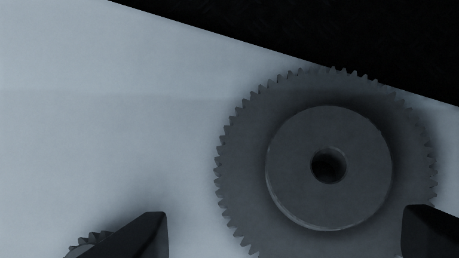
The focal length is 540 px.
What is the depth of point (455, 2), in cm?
17.8
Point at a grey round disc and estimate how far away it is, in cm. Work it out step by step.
Pixel: (280, 177)
Endpoints: (215, 161), (436, 161)
Size in pixels = 436 − 215 = 221 px
Actual size ≈ 6.2 cm
Distance from the camera = focal length × actual size ÷ size in pixels = 540 × 6.2 ÷ 221 = 15.1 cm
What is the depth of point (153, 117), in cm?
16.7
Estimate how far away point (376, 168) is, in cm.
14.0
